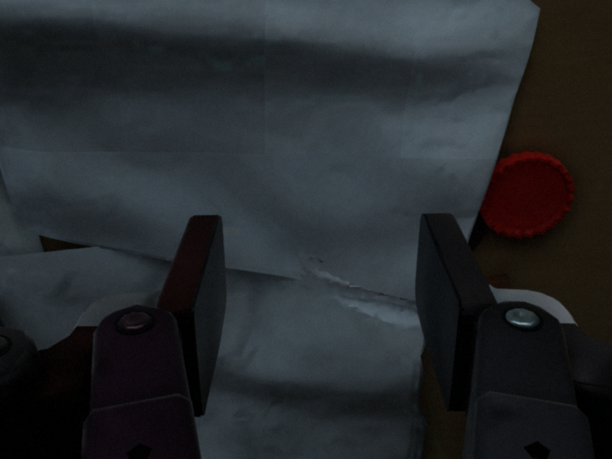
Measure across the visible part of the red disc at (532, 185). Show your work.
Physical size ≈ 3.3 cm
Edge pixels: (515, 237), (544, 153)
Apparent size = √((544 - 515)² + (237 - 153)²) = 89 px
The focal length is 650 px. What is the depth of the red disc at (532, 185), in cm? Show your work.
Depth = focal length × physical size / apparent size = 650 × 3.3 / 89 = 24.1 cm
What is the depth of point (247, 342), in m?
0.262
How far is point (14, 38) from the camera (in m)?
0.173
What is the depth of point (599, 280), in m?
0.251
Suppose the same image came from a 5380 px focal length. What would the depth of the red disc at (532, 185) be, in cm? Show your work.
Depth = focal length × physical size / apparent size = 5380 × 3.3 / 89 = 199.5 cm
